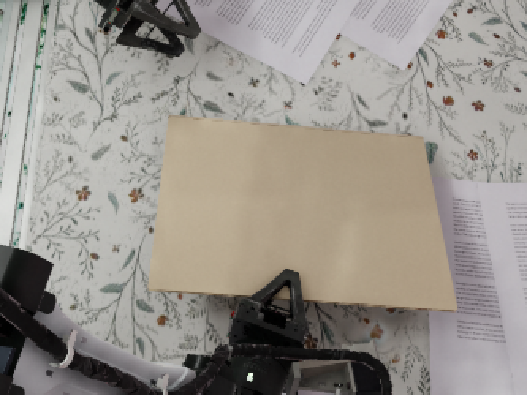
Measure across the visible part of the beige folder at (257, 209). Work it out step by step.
True size ≈ 30.9 cm
Opposite edges: (158, 202), (439, 223)
Size in pixels = √((439 - 158)² + (223 - 202)²) = 282 px
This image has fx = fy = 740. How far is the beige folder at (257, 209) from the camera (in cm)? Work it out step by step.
Depth = focal length · true size / size in pixels = 740 · 30.9 / 282 = 81.1 cm
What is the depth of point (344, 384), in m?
0.670
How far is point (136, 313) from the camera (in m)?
0.819
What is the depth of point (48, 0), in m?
1.022
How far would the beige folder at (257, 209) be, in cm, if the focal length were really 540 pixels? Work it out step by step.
Depth = focal length · true size / size in pixels = 540 · 30.9 / 282 = 59.2 cm
